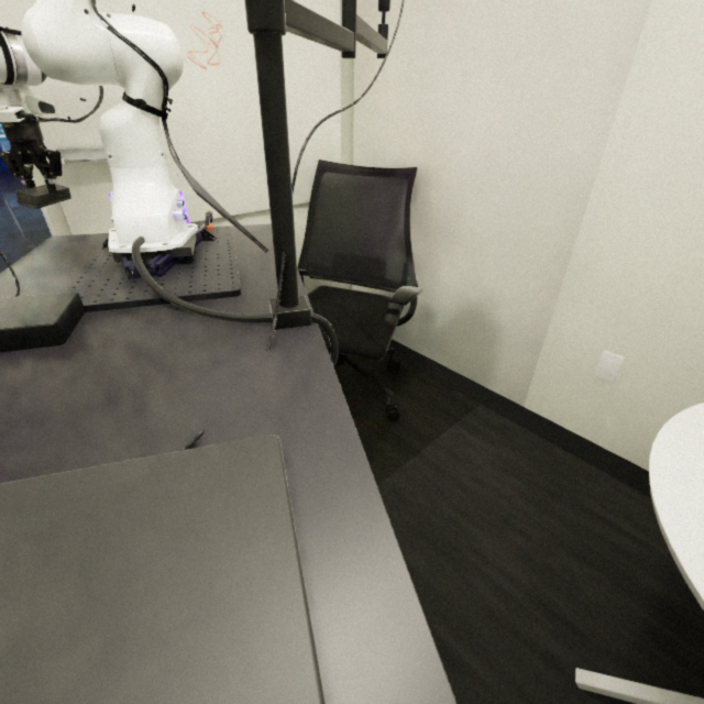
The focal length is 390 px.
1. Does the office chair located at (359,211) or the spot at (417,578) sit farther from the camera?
The office chair located at (359,211)
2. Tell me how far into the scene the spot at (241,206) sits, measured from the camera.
Approximately 1.68 metres
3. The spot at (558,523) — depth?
Approximately 1.41 metres
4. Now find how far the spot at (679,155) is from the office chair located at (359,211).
Approximately 1.17 metres
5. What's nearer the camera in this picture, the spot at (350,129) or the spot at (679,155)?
The spot at (679,155)
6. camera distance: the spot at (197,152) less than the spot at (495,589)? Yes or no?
No
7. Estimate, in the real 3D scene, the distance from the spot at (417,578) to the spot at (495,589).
Approximately 0.24 metres
